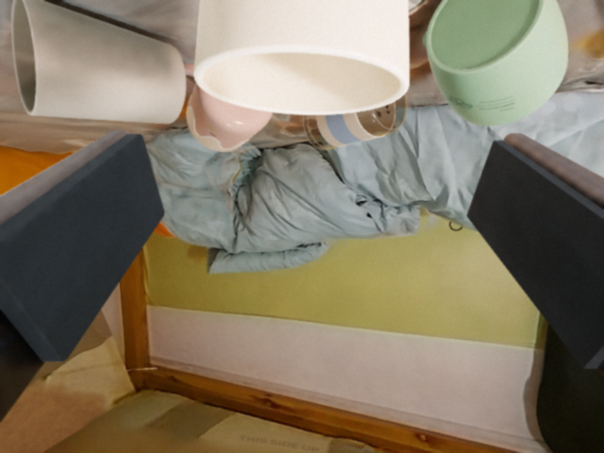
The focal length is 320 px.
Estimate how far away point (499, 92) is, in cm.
23.2
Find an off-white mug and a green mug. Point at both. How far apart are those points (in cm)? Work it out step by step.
Off-white mug: at (63, 48), depth ≈ 22.0 cm
Green mug: at (502, 48), depth ≈ 20.8 cm
Difference across the image ≈ 29.7 cm
Depth difference = 22.0 − 20.8 = 1.2 cm
Distance = √(difference across the image² + depth difference²) = √(29.7² + 1.2²) = 29.7 cm
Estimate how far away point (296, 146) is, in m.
0.71
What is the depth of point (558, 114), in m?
0.39
